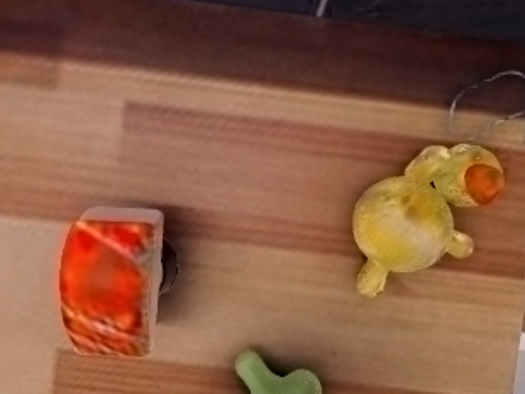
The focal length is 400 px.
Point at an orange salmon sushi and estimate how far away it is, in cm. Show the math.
Position in the image: (114, 244)
Opposite edges: (104, 355), (114, 206)
Apparent size = √((114 - 104)² + (355 - 206)²) = 149 px
Actual size ≈ 5.6 cm
Depth = focal length · actual size / apparent size = 400 · 5.6 / 149 = 15.0 cm
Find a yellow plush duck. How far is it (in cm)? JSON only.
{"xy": [408, 212], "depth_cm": 15.3}
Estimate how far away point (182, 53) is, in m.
0.19
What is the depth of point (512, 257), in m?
0.19
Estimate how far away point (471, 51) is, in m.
0.19
